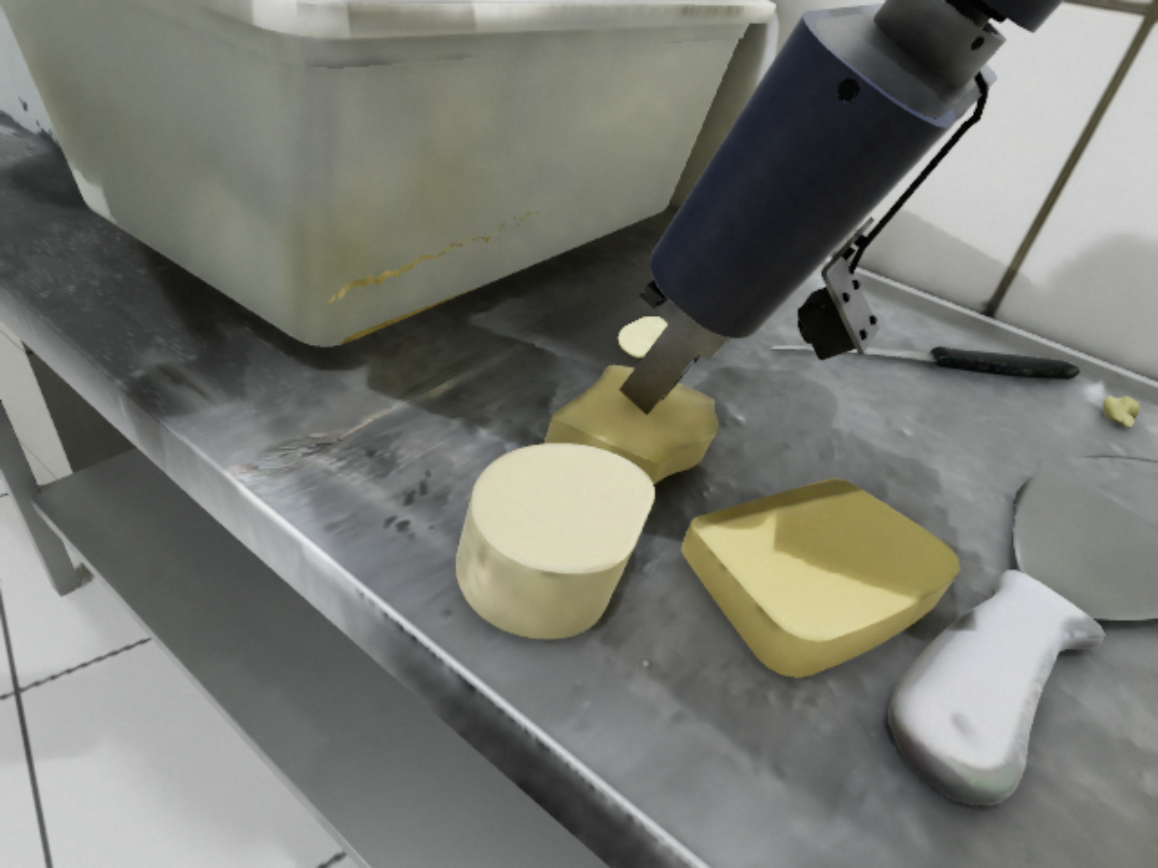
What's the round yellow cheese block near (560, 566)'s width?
6.0 centimetres
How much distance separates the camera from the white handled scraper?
31.0 centimetres
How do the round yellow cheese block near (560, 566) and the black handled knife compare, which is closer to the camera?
the round yellow cheese block
